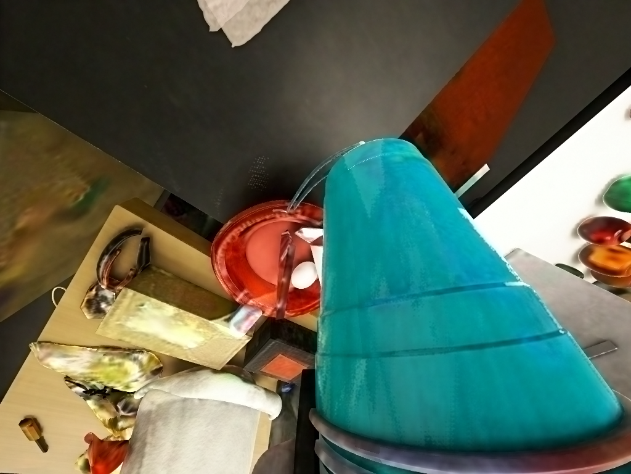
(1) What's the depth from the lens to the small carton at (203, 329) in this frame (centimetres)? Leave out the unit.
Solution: 25.3
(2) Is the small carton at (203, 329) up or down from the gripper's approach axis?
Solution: down
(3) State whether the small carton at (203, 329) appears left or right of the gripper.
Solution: left
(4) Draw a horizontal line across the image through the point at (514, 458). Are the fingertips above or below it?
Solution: above
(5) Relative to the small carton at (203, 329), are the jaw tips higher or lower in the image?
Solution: lower
